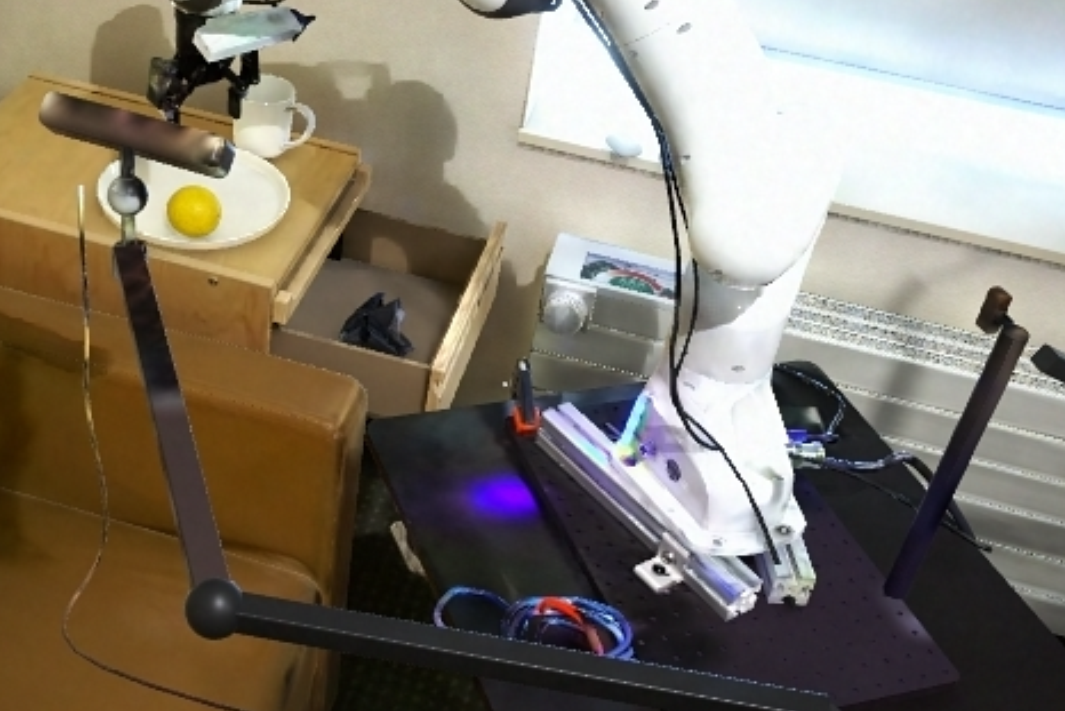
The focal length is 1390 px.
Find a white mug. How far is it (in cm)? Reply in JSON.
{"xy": [270, 97], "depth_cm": 206.0}
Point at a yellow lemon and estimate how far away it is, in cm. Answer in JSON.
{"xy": [186, 211], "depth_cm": 181.3}
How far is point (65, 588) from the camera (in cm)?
170.2
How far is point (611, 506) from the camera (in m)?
1.48
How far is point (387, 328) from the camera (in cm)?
195.7
